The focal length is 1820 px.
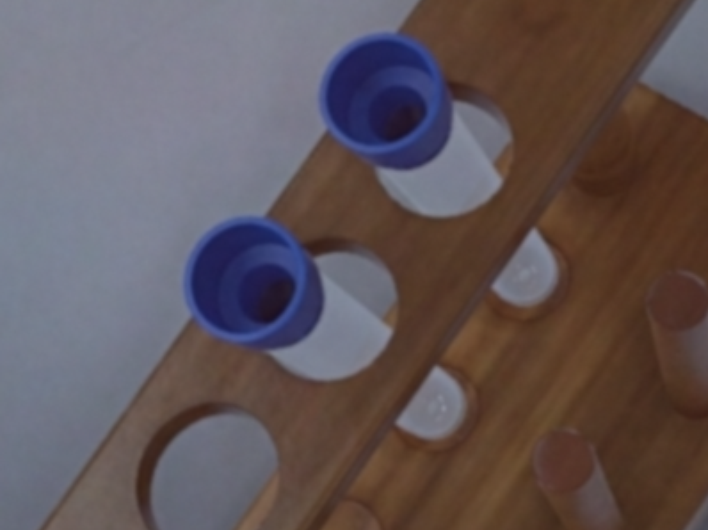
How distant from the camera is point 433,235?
26.5 centimetres

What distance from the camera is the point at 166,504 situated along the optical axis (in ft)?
1.151

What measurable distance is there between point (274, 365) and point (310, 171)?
0.030 m

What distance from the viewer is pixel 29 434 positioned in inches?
14.26

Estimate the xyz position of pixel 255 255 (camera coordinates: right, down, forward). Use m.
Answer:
(-0.013, -0.001, 0.238)

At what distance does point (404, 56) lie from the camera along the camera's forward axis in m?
0.237

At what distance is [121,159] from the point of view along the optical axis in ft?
1.236

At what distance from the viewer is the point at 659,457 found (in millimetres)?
317

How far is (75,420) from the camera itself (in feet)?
1.184

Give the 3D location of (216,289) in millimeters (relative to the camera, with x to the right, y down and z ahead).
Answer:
(-18, 3, 237)

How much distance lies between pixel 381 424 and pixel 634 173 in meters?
0.095

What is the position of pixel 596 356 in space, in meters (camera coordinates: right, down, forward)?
(0.043, 0.016, 0.325)

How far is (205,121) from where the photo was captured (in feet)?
1.229

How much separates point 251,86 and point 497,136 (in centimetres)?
5.3

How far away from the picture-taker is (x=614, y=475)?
31.8cm

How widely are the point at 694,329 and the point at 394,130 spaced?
0.055m
